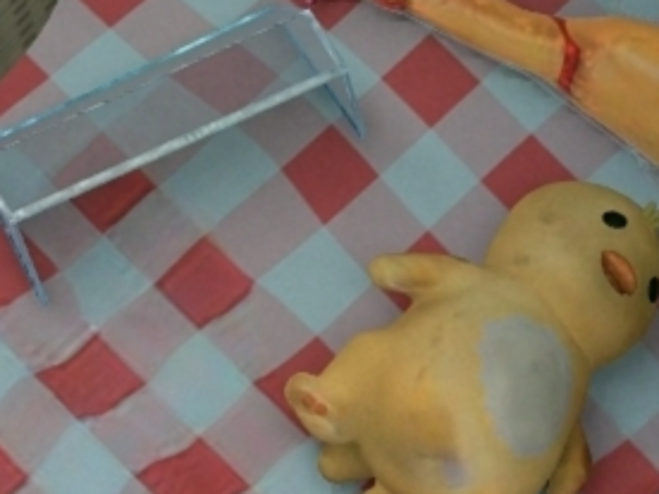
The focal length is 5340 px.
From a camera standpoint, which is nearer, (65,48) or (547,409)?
(547,409)

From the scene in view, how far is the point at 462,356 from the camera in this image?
2.75 metres

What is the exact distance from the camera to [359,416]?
109.03 inches

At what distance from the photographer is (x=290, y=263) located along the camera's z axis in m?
2.90

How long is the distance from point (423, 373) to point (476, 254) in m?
0.16

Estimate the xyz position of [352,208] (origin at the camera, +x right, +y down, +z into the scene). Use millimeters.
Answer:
(12, -21, 2905)

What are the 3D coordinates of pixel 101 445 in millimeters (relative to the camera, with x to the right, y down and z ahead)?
(-122, 106, 2862)

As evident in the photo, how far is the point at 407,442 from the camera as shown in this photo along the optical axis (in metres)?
2.75

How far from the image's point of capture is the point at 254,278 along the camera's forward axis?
113.89 inches

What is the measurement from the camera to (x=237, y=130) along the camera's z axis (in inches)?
115.22

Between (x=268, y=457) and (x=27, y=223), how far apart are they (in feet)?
0.63

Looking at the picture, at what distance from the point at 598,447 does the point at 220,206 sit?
24.9cm

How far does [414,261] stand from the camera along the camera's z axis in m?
2.78

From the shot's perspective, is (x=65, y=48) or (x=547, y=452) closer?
(x=547, y=452)

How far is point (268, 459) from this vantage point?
2853mm
